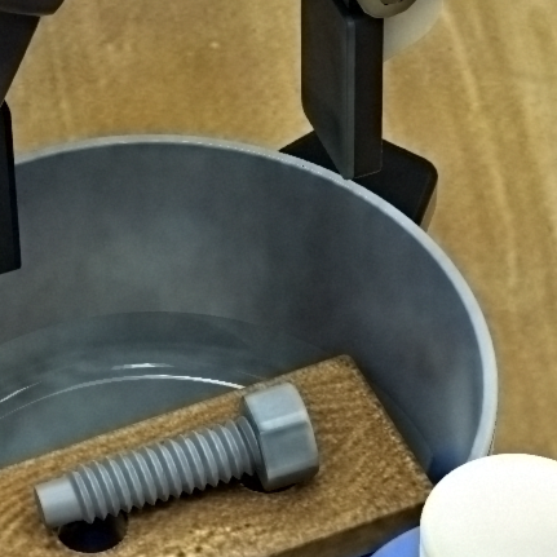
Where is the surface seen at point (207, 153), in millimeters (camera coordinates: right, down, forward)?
(-14, -24, 713)

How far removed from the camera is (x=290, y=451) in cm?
68.6

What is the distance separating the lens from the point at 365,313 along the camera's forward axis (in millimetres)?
721

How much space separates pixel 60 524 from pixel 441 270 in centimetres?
8.5

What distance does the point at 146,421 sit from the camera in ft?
2.32

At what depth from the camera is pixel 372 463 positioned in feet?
2.30

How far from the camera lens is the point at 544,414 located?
0.75 metres

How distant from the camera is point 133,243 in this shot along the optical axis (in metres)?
0.73

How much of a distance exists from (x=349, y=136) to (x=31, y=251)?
4.02 inches

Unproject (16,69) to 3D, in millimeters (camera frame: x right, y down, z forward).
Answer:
(-42, -34, 601)

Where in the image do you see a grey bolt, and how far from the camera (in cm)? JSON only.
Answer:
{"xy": [277, 454], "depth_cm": 68.5}

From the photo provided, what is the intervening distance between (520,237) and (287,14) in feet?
0.28

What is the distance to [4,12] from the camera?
1.941ft

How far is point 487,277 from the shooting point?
77.4 centimetres

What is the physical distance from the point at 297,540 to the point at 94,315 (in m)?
0.08
